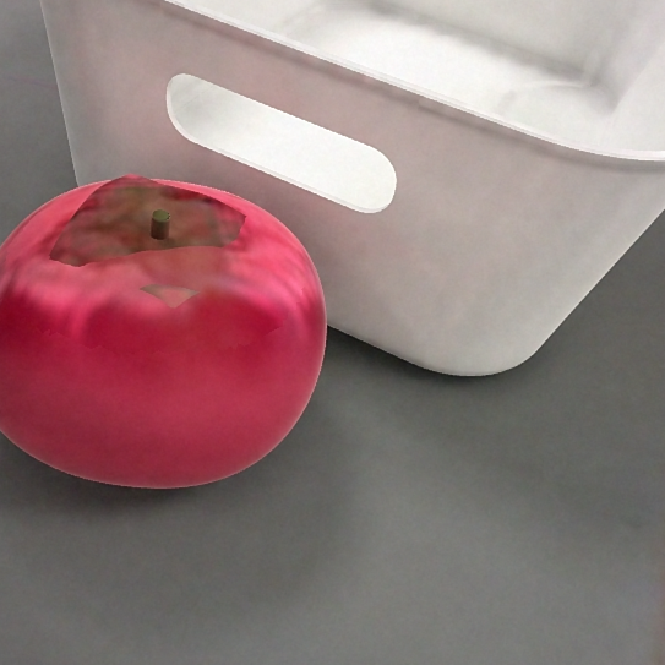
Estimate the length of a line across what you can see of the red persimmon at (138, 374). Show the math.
True size: about 7.3 cm
Edges: (120, 484), (171, 181)
Size in the image = sqrt((171 - 120)^2 + (484 - 181)^2) = 307 px
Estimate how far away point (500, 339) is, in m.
0.21
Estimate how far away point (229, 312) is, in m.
0.15
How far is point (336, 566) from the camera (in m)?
0.18
